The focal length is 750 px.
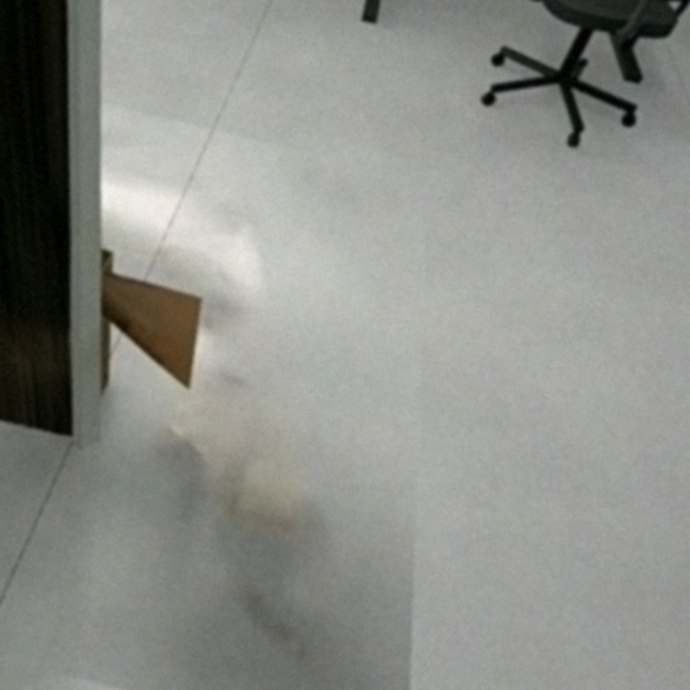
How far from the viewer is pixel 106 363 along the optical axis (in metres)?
1.712

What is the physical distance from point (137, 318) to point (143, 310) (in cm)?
2.2

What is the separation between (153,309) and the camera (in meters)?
1.404

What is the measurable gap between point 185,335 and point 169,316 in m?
0.054

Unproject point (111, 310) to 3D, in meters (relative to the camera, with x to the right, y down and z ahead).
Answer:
(-0.438, -0.062, 1.376)

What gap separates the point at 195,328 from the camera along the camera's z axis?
140.1 cm

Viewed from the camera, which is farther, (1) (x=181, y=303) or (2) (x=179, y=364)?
(1) (x=181, y=303)

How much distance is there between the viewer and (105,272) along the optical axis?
143.2 cm

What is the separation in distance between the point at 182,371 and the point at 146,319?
138 millimetres

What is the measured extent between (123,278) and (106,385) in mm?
439

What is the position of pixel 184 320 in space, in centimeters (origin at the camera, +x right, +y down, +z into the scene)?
(-30.3, -4.4, 140.5)

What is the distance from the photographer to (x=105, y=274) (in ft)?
4.692

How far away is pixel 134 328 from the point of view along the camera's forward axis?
4.475 ft

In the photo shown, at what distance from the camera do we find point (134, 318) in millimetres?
1379

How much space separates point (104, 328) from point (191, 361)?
34.7cm

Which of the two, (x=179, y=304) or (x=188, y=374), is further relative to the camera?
(x=179, y=304)

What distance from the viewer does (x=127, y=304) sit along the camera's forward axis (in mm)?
1395

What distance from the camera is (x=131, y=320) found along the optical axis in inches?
54.05

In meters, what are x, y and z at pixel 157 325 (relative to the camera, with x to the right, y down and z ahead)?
(-0.348, -0.035, 1.382)

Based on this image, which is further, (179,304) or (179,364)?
(179,304)

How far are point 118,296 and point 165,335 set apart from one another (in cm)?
13.0
